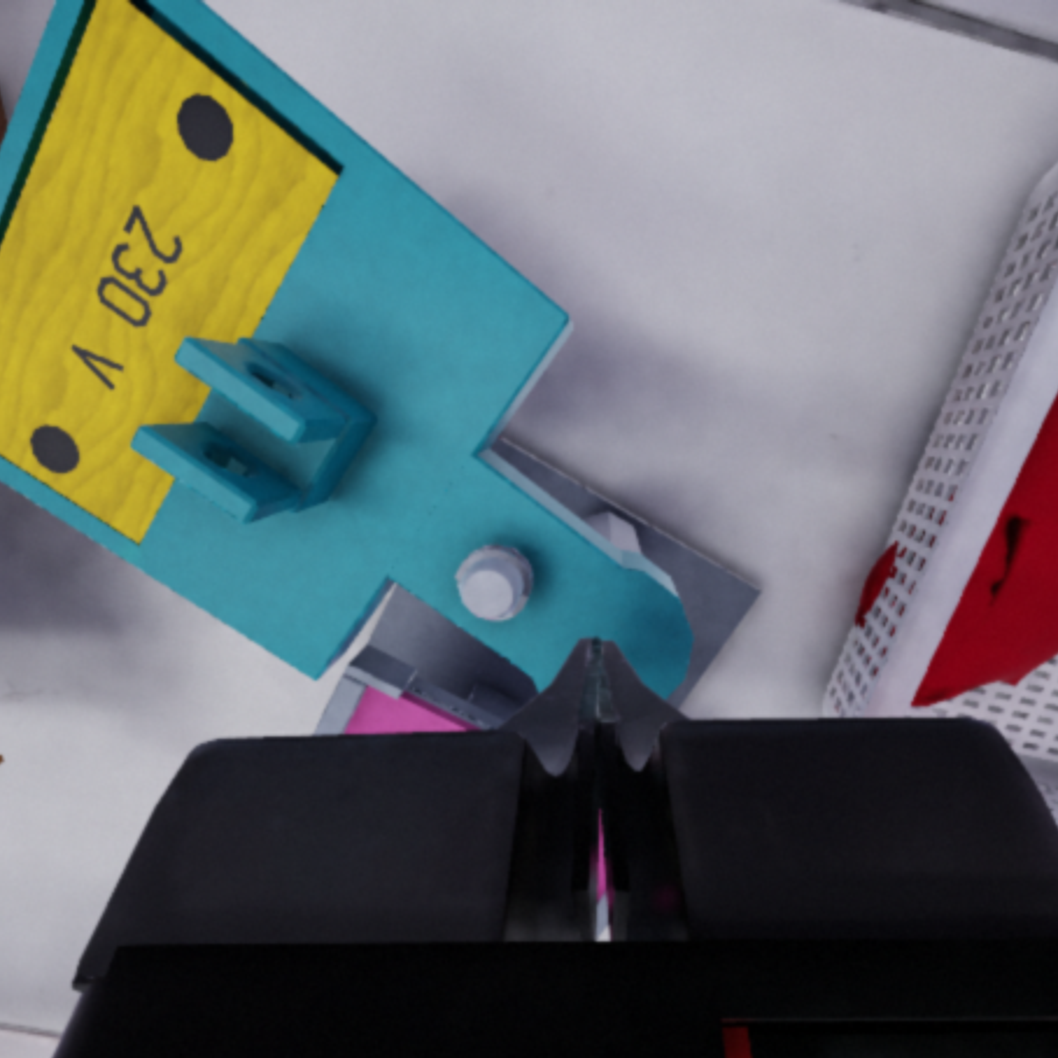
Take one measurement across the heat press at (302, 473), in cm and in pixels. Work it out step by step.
Actual size ≈ 13.4 cm
Edges: (192, 603), (493, 249)
Apparent size = √((493 - 192)² + (603 - 249)²) = 465 px
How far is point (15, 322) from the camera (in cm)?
15.0
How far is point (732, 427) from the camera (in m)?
0.29
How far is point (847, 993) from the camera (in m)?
0.03
